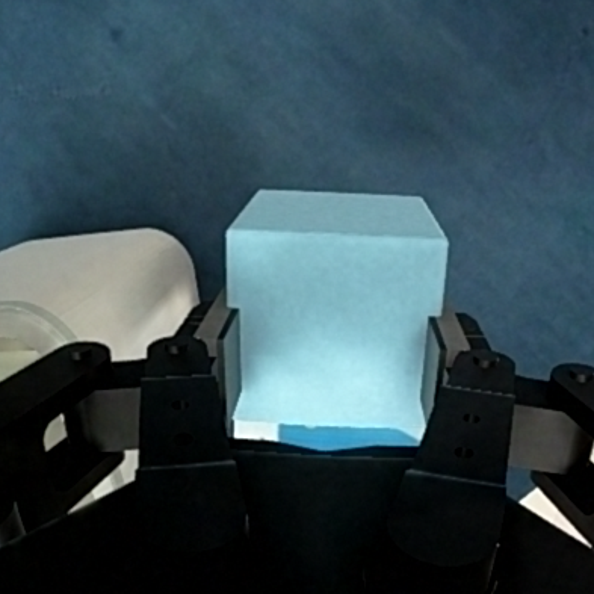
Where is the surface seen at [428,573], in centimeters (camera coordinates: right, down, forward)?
(1.2, 2.7, 5.3)

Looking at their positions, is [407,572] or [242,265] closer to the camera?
[407,572]

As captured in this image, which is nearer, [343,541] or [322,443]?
[343,541]

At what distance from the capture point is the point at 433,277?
0.132 m

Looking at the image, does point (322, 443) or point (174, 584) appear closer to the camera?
point (174, 584)

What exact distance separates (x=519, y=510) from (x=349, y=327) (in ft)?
0.234

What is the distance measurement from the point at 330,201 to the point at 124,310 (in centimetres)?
11.6

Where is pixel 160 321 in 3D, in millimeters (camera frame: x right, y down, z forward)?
(-65, 12, 279)

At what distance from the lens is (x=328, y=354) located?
0.141 metres

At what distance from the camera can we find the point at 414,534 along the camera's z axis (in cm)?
5.7

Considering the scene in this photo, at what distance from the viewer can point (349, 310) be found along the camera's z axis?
0.136m

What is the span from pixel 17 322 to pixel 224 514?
15.7 cm

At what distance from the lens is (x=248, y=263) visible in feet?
0.440

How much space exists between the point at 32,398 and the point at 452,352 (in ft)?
0.263

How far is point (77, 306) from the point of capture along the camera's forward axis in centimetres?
21.2

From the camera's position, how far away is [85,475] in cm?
10.6

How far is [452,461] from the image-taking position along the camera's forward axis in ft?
0.239
